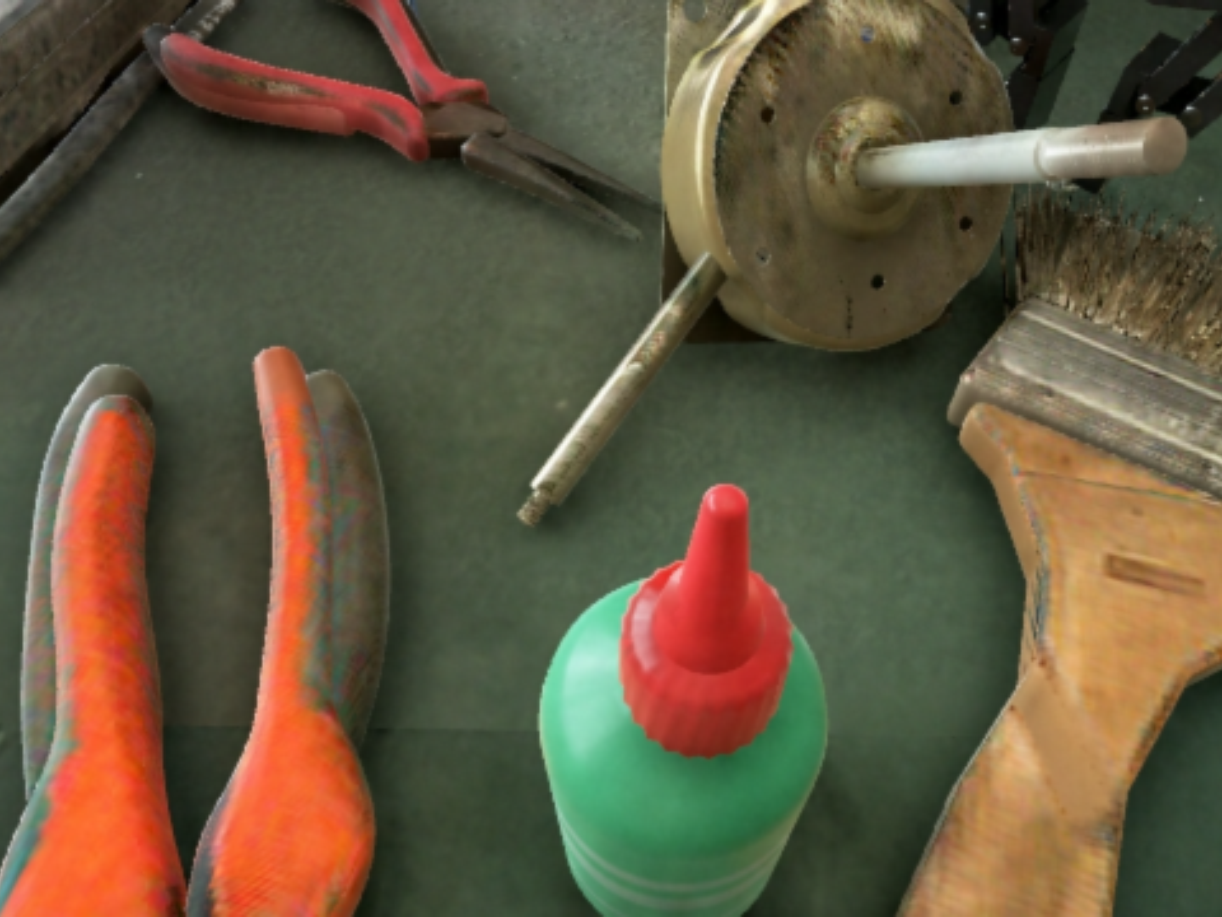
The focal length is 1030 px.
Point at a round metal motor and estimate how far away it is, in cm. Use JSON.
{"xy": [749, 212], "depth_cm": 20.8}
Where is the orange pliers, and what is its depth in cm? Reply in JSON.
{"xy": [87, 523], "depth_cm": 19.3}
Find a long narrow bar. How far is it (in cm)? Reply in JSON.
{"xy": [14, 225], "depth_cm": 25.4}
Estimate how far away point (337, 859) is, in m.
0.161
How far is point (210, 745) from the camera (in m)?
0.188
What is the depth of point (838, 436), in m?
0.231
